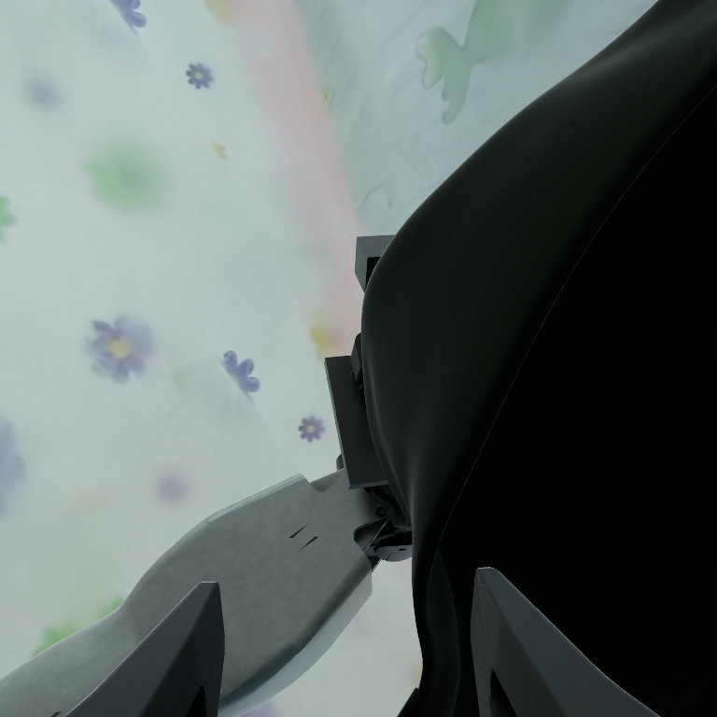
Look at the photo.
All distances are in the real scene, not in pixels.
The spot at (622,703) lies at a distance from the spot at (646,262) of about 0.188 metres.
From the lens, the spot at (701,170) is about 0.207 metres away.
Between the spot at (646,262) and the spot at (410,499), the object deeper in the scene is the spot at (646,262).
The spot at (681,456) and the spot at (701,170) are 0.094 metres apart.
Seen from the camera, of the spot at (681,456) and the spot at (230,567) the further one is the spot at (230,567).
